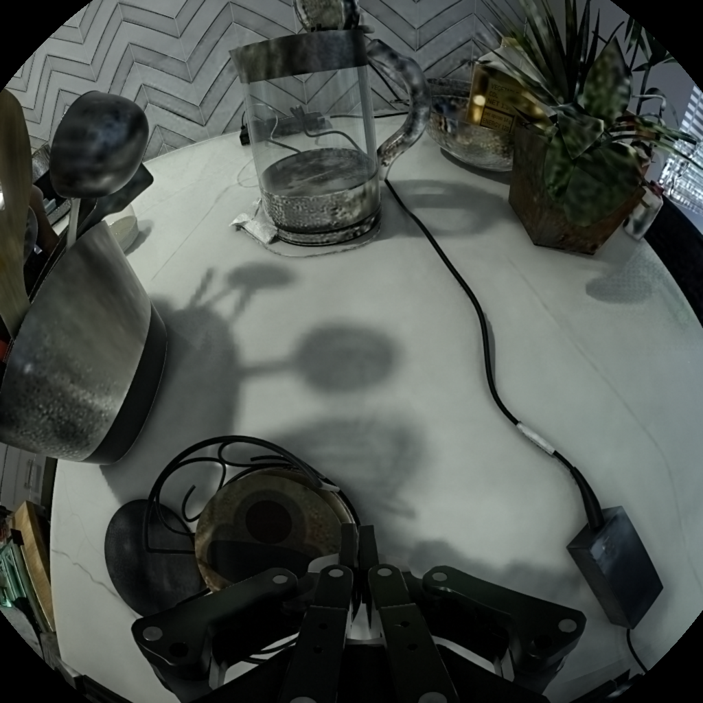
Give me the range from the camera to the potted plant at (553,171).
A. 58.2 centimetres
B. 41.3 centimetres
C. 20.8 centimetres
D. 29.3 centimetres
C

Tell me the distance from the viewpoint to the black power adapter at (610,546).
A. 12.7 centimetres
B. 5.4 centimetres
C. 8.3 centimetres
A

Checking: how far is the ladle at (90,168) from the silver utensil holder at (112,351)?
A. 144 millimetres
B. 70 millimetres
A

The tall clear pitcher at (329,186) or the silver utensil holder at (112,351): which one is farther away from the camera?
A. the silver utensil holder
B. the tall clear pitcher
B

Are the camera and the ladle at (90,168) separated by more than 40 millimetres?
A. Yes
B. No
A

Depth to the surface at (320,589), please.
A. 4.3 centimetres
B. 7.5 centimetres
B

